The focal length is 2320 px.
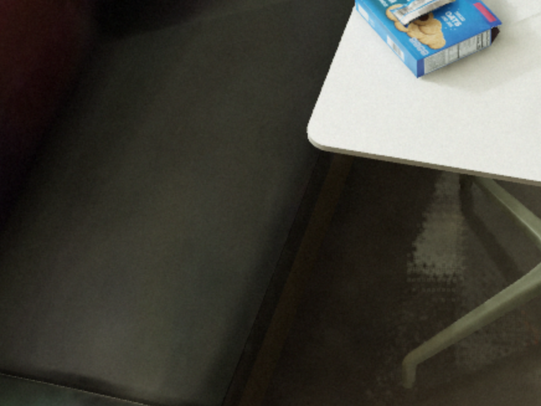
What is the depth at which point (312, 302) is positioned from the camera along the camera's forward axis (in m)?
4.447

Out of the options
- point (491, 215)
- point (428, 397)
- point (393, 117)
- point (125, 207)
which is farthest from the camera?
point (491, 215)

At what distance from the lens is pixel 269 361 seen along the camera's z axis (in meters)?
4.176

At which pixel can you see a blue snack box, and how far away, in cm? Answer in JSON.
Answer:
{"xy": [427, 40], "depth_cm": 378.6}

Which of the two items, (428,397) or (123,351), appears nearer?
(123,351)

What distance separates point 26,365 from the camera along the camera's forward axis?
12.319ft

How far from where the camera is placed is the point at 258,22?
4.272 m

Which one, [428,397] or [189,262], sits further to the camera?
[428,397]

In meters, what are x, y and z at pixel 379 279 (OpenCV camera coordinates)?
(0.210, 0.149, 4.475)

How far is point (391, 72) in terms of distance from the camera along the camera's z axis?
3798mm

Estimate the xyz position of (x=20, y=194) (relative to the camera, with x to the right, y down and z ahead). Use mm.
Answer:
(-433, -15, 4013)

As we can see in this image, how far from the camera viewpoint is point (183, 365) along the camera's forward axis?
374.3cm

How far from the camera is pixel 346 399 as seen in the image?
428.5 centimetres

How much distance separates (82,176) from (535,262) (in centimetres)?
96.6

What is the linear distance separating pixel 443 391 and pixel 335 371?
207 millimetres

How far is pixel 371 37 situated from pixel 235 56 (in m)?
0.427

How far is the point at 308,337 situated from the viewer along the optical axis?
439.0 cm

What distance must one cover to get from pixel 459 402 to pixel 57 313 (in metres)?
0.846
